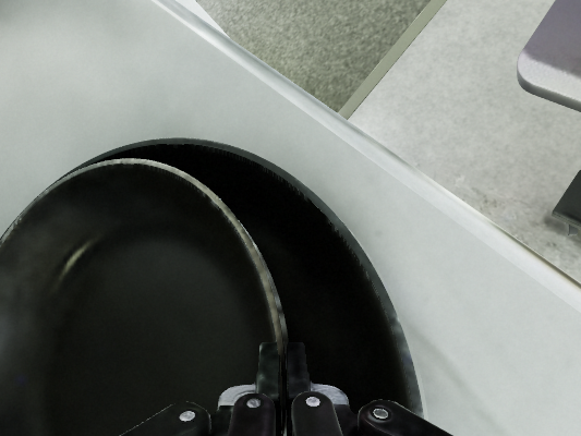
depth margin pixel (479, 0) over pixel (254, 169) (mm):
997
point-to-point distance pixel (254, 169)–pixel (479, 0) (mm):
1226
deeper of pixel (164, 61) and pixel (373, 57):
pixel (373, 57)
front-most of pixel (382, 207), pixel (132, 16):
pixel (382, 207)
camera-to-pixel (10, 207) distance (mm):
356
